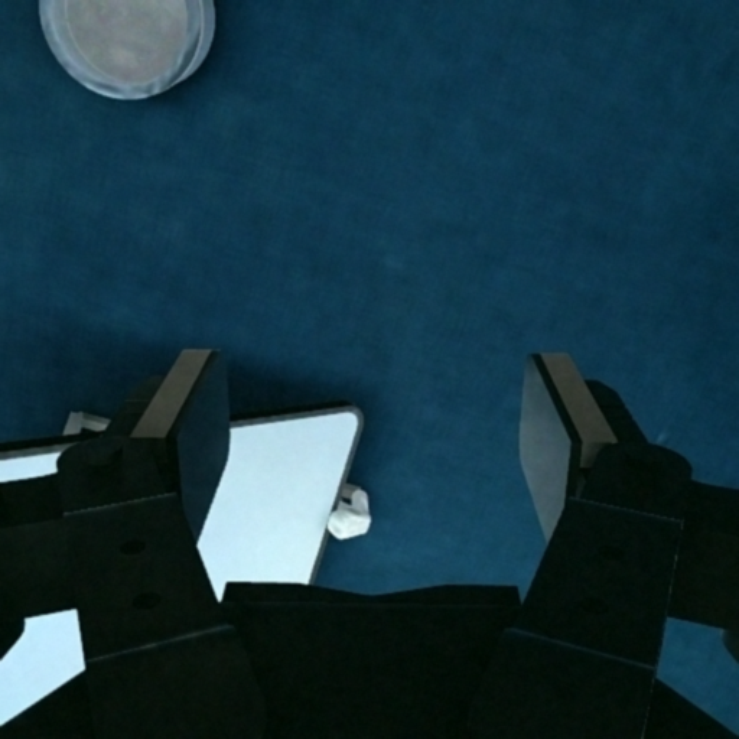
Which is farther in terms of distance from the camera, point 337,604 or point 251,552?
point 251,552

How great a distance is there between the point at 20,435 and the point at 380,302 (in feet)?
0.644

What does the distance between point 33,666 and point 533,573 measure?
0.256 metres

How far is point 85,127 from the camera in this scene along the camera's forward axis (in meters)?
0.382

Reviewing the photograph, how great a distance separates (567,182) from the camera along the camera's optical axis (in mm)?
387

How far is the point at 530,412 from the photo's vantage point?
15.1 centimetres

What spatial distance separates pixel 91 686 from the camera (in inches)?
2.57

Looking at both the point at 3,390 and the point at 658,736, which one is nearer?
the point at 658,736

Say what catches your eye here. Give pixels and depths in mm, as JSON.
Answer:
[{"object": "easel", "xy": [342, 526], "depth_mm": 409}]

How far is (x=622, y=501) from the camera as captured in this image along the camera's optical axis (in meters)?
0.104

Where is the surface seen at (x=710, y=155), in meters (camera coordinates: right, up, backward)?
(0.150, 0.094, -0.382)

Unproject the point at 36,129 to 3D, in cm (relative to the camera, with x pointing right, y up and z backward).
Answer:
(-14.7, 10.6, -38.3)

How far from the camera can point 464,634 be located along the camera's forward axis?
84mm

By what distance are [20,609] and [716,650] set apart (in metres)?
0.461

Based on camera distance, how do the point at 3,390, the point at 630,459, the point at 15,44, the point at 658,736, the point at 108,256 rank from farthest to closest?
the point at 3,390
the point at 108,256
the point at 15,44
the point at 630,459
the point at 658,736

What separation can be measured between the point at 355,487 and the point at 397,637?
0.367 meters

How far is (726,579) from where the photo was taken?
0.359ft

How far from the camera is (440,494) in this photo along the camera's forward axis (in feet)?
1.479
